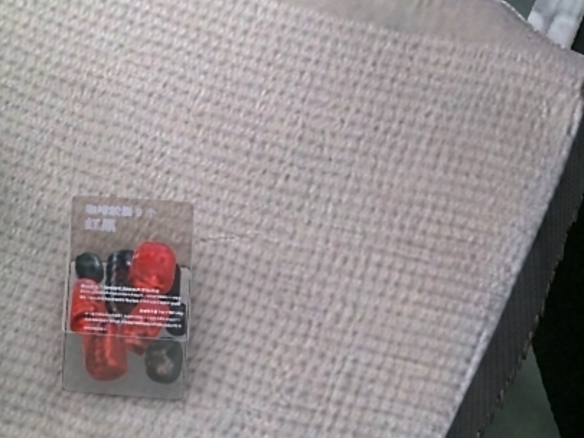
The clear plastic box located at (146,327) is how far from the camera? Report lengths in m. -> 2.26
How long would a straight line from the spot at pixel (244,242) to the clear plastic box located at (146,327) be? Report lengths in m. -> 0.16
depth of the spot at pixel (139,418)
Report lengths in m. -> 2.32
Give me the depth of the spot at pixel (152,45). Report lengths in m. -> 2.49
